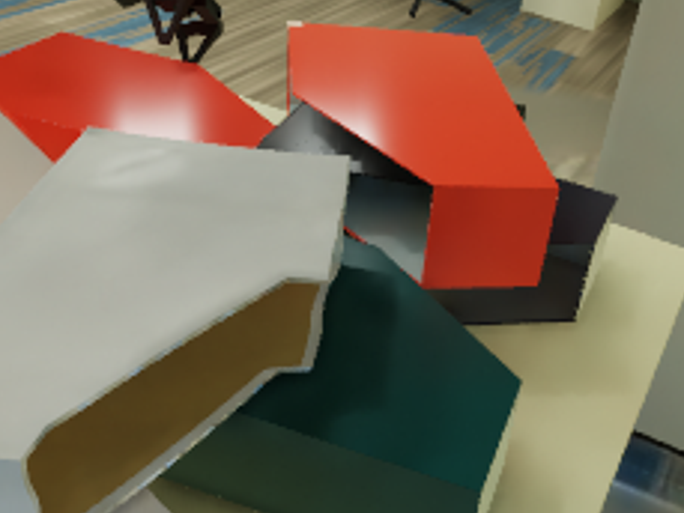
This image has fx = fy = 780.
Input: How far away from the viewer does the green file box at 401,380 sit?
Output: 0.655 metres
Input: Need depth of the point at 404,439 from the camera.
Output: 0.606 metres
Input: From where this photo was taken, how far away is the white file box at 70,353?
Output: 0.513 metres
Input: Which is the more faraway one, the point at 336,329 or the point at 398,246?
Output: the point at 398,246
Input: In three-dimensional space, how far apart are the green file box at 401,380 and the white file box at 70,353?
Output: 0.255 metres
